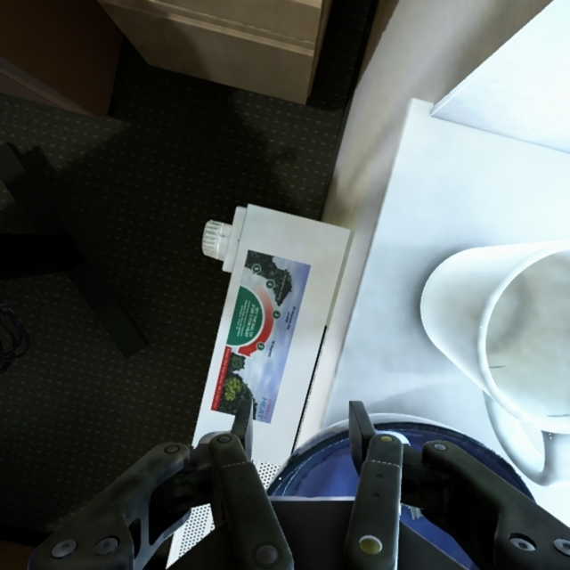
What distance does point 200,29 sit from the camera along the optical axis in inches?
26.14

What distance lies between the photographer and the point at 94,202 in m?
1.033

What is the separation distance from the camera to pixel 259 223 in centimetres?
43.3

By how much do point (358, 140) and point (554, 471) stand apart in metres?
0.530

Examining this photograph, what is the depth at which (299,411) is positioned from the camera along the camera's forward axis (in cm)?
46.1

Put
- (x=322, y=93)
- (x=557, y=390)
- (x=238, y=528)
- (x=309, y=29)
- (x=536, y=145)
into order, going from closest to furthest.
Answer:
(x=238, y=528) < (x=557, y=390) < (x=536, y=145) < (x=309, y=29) < (x=322, y=93)

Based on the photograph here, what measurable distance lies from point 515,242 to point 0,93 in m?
1.271

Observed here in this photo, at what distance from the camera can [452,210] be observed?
26.8 cm

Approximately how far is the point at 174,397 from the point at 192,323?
0.227 meters

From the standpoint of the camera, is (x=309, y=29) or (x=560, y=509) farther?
(x=309, y=29)

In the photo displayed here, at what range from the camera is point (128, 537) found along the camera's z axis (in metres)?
0.096

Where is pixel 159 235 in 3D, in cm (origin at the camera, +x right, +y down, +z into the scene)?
(-34.5, -13.6, 104.2)

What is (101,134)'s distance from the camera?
101.3 cm

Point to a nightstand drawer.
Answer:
(263, 70)

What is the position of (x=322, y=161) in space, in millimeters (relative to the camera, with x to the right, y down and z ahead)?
(102, -332, 1015)

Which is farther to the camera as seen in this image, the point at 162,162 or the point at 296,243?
the point at 162,162

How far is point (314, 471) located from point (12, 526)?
4.416 feet

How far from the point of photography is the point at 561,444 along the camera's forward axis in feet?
0.614
